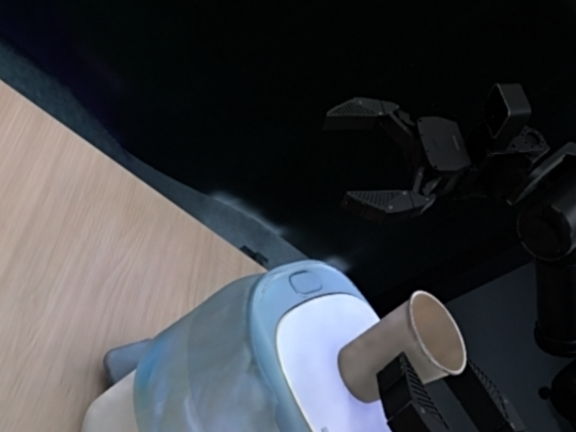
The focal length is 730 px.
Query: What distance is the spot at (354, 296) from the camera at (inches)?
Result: Approximately 25.9 inches.
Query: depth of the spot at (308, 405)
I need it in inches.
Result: Approximately 21.1 inches.
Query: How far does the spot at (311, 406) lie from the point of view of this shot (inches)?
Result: Approximately 21.1 inches.
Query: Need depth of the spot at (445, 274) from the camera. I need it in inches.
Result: Approximately 79.9 inches.
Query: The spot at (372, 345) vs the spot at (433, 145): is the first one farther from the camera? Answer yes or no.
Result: No.
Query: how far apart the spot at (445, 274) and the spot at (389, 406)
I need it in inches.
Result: Approximately 62.3 inches.
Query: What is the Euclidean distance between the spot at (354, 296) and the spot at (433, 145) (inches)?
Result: Approximately 10.7 inches.
